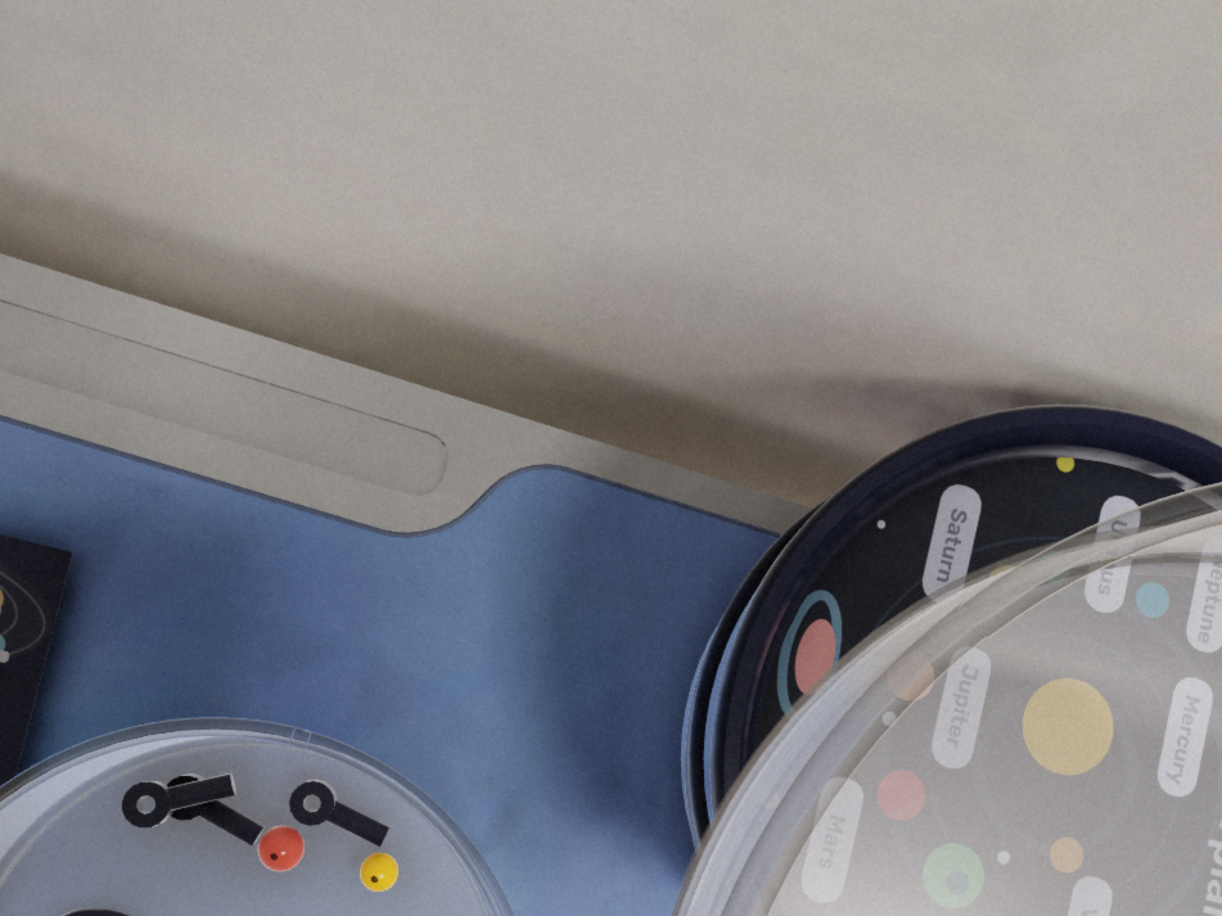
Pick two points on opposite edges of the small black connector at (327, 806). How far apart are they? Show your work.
Physical size ≈ 2.0 cm
Opposite edges: (291, 796), (381, 822)
Apparent size = √((381 − 291)² + (822 − 796)²) = 94 px
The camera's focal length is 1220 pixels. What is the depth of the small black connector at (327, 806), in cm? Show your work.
Distance from the camera = focal length × physical size ÷ apparent size = 1220 × 2.0 ÷ 94 = 26.0 cm
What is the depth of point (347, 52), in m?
0.176
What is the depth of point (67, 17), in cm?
19.2
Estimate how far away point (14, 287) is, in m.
0.268
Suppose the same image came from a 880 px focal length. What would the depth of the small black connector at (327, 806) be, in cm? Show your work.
Distance from the camera = focal length × physical size ÷ apparent size = 880 × 2.0 ÷ 94 = 18.7 cm
